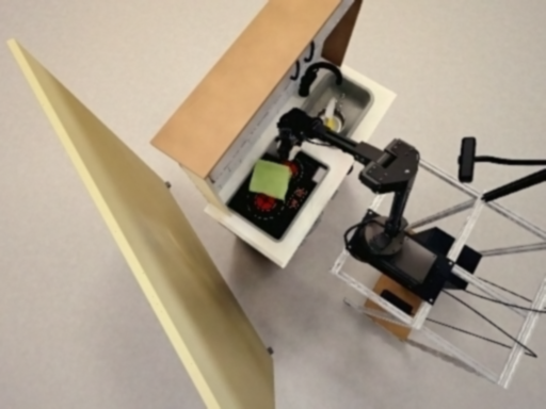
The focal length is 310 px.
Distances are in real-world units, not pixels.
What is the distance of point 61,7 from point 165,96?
35.90 inches

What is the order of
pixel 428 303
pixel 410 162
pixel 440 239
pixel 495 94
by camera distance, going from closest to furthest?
pixel 410 162
pixel 428 303
pixel 440 239
pixel 495 94

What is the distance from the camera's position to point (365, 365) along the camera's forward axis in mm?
1422

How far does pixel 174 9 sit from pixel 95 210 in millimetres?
1298

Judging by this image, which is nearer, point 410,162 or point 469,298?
point 410,162

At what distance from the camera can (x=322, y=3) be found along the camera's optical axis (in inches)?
21.43

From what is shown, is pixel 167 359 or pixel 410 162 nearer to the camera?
pixel 410 162

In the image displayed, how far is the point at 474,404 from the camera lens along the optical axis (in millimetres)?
1388

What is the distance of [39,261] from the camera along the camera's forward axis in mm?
1522

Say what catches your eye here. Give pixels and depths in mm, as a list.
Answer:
- silver pan [340, 120]: 1035 mm
- green folded cloth [268, 178]: 908 mm

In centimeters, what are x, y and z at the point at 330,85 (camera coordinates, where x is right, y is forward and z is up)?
(19.3, 105.0, 40.2)

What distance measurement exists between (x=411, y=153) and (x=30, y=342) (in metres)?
1.782

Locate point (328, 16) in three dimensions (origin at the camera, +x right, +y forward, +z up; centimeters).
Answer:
(9.7, 53.8, 32.6)

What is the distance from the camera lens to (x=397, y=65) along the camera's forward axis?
5.939ft

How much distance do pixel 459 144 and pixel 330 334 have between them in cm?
122.5

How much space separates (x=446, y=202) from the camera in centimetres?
161.2

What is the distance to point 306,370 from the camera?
141.5cm

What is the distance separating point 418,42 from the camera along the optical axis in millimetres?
1851
